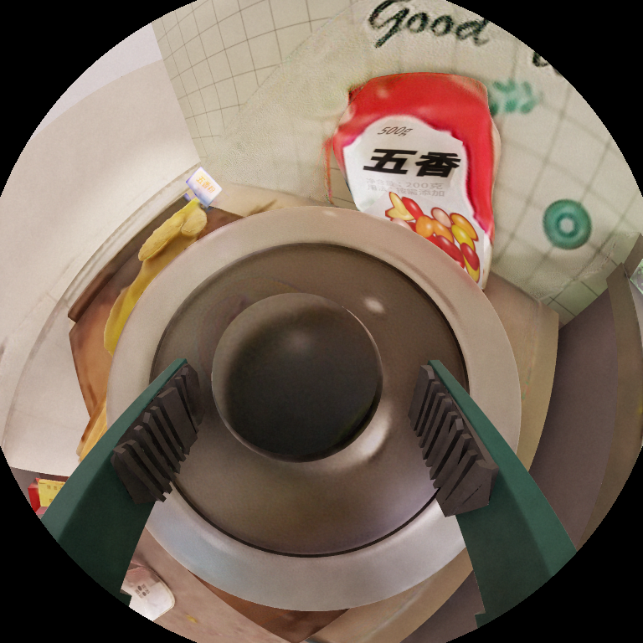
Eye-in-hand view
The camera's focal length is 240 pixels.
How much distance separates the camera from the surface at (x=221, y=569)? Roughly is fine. 7 centimetres
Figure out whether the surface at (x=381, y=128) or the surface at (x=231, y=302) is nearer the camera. the surface at (x=231, y=302)
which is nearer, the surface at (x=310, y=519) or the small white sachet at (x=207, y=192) the surface at (x=310, y=519)
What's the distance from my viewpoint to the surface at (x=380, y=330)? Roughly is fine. 11 centimetres
